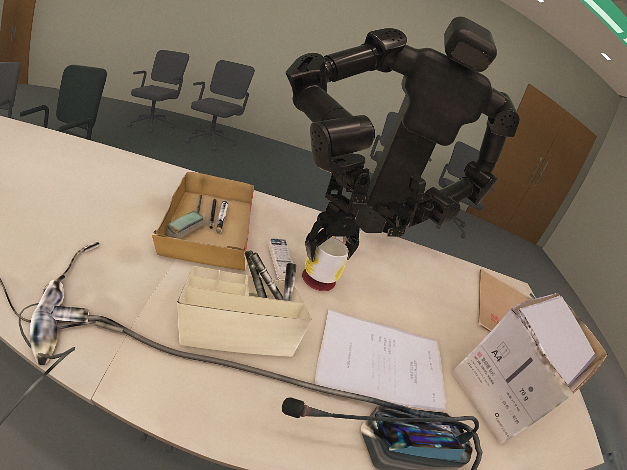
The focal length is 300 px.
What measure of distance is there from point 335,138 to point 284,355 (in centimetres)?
43.1

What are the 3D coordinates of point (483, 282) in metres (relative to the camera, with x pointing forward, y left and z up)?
(1.009, -0.635, -0.179)

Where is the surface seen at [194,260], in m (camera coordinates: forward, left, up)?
(0.688, 0.284, -0.061)

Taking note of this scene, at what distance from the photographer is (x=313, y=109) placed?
0.639 meters

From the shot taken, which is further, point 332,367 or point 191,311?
point 332,367

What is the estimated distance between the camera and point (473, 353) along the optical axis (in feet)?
1.936

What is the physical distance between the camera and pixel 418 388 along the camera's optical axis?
22.59 inches

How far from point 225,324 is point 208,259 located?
24.7cm

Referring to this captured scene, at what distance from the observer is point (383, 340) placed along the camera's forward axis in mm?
667

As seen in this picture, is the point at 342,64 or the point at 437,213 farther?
the point at 437,213

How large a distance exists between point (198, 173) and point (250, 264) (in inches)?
17.20

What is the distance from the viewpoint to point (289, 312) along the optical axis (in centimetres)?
57.0

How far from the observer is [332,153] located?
58.2 cm

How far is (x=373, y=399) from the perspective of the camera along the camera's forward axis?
1.647 feet

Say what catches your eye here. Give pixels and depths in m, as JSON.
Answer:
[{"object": "white cardboard box", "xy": [517, 390], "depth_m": 0.472}, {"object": "black marker", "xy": [289, 272], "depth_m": 0.643}, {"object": "black cable", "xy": [153, 344], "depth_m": 0.475}, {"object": "white desk organizer", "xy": [217, 300], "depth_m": 0.530}]

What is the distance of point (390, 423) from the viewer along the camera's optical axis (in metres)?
0.464

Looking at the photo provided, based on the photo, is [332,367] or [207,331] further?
[332,367]

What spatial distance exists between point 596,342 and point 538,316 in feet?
0.952
